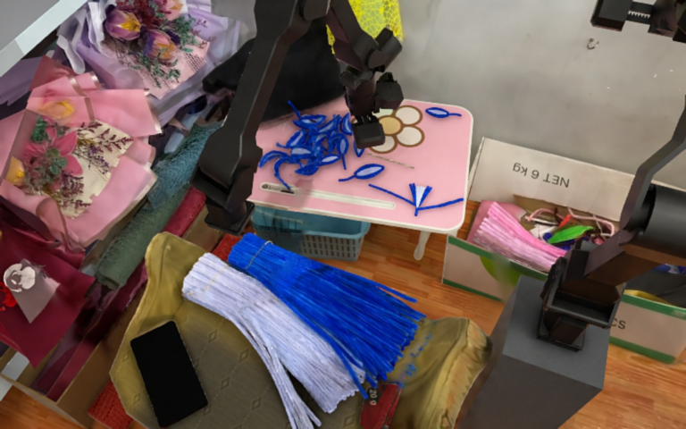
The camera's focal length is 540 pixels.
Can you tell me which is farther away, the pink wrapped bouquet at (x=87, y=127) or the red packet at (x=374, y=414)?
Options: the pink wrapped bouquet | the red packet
the pink wrapped bouquet
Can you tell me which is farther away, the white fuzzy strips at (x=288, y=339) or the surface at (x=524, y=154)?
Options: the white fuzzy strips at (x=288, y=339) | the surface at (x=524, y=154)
the surface at (x=524, y=154)
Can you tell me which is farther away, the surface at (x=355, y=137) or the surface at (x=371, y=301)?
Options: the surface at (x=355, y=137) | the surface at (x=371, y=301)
the surface at (x=355, y=137)
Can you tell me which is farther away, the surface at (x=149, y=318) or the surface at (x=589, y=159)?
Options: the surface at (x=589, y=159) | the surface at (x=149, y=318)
the surface at (x=589, y=159)
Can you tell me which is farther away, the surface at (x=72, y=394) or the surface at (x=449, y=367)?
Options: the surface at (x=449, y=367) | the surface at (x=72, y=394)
the surface at (x=72, y=394)
